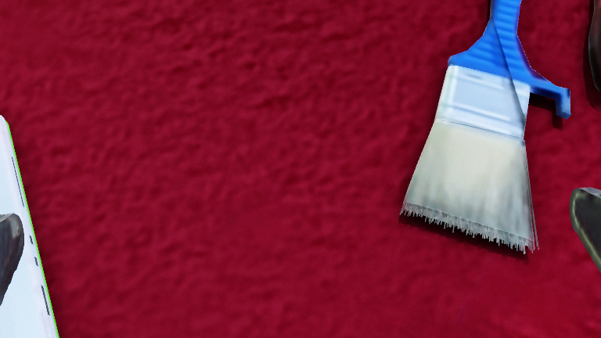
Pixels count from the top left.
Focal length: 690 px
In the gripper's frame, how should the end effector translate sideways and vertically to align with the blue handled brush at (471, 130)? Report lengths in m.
0.090m to the right; 0.051m down
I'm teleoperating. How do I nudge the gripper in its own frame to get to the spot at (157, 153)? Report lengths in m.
0.058m to the left; 0.061m down; 0.182m forward
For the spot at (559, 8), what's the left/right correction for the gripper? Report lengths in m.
0.149m to the right
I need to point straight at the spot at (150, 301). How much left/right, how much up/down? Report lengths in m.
0.059m to the left; 0.113m down
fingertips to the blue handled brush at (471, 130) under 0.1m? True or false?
false
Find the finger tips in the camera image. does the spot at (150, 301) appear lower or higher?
lower
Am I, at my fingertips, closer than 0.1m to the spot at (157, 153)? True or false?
false
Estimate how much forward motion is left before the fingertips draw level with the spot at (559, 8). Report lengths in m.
0.238m
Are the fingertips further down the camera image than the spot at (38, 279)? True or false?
false
